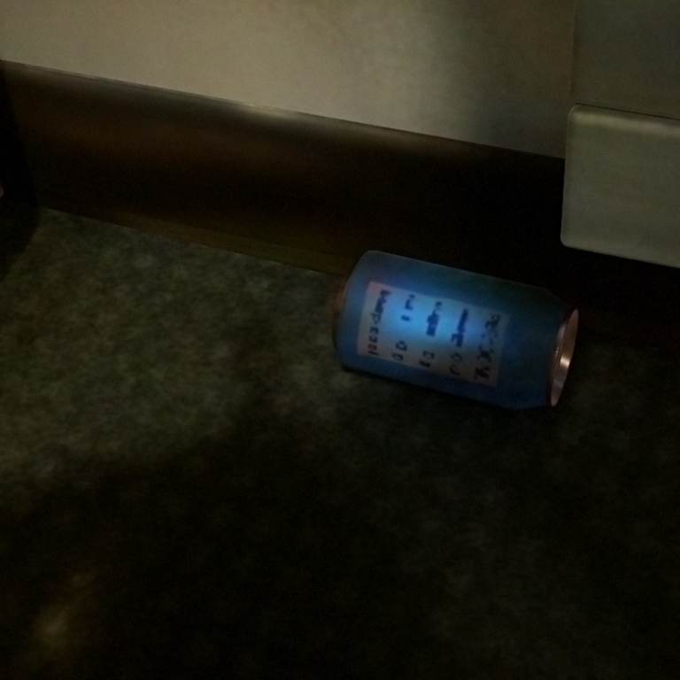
The blue can @ (x=412, y=343) sits 73 cm from the camera.
The distance from the camera to the spot at pixel (x=139, y=186) is 86 cm.
The spot at pixel (x=373, y=439) sits 75 cm from the camera.
The z-distance from the camera to the spot at pixel (x=128, y=443) is 76 cm.
The distance between the camera and the spot at pixel (x=418, y=397) comes out to 77 cm.
The distance between the lens and the spot at pixel (x=67, y=128) is 85 cm.
